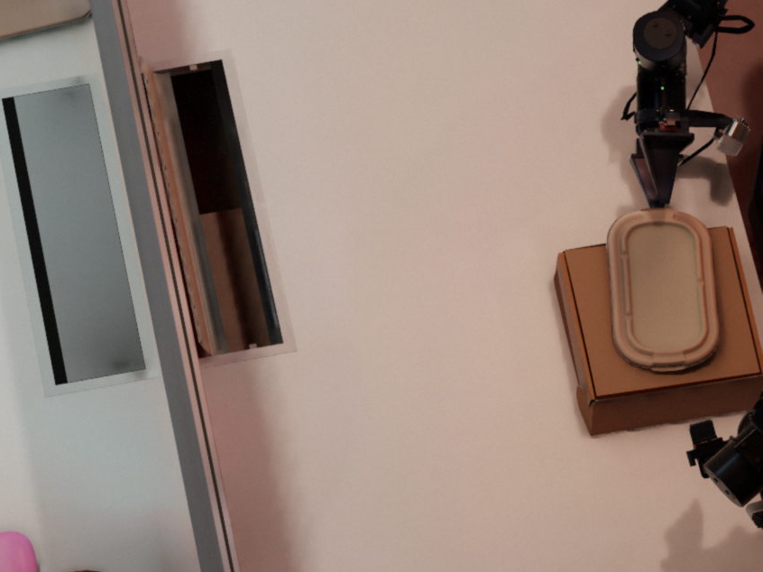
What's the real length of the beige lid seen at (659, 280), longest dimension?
~0.7 ft

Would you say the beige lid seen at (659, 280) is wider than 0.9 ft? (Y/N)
N

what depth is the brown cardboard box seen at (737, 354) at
~13.8 ft

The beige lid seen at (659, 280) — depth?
~13.8 ft

